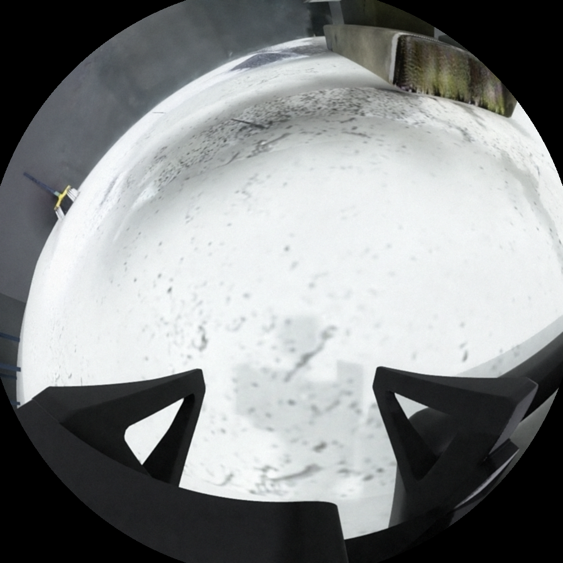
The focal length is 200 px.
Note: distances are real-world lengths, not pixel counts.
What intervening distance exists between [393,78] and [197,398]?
78.1 centimetres

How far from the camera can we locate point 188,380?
7.5 centimetres

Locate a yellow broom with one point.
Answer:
(65, 197)

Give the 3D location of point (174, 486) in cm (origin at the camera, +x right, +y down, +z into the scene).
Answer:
(-1.4, 2.8, 1.5)

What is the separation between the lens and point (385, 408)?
0.248 feet

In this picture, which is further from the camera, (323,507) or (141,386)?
(141,386)

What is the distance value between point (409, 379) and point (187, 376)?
9.1cm

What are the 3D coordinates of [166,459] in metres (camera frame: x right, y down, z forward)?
(-0.046, 0.071, 0.050)

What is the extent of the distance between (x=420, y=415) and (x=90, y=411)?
0.573ft

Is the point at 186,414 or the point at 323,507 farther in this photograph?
the point at 186,414

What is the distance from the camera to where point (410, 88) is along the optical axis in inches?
12.31

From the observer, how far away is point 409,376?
6.3 cm

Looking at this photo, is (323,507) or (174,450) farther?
(174,450)

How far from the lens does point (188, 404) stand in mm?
76

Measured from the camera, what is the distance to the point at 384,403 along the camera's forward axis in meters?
0.08

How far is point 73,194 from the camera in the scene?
0.84m

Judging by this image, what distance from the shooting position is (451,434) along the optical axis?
65 millimetres

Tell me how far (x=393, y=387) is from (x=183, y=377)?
0.296 ft
